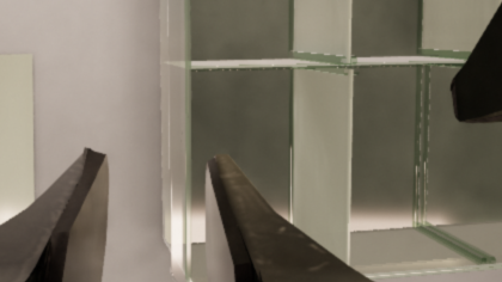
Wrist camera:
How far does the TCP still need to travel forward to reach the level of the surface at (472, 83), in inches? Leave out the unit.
1.5
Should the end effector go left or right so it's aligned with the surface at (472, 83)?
right
